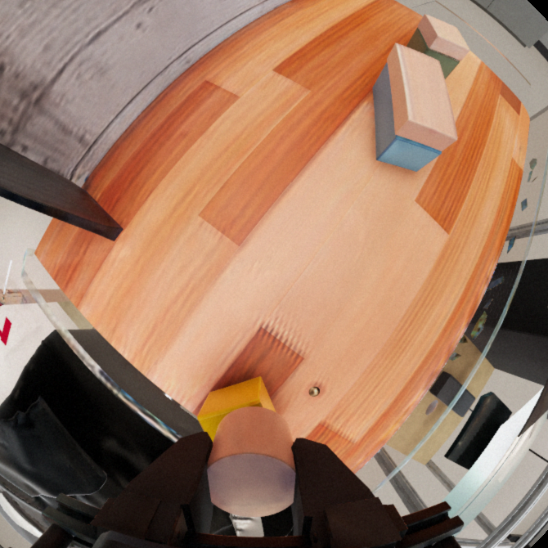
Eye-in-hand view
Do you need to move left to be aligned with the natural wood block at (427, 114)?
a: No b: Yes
a: No
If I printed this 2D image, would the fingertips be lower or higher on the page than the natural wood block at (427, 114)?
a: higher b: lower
b: lower
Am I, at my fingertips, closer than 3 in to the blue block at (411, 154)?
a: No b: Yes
a: No
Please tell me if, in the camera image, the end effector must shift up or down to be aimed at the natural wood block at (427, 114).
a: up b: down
a: up
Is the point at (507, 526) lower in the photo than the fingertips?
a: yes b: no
a: yes
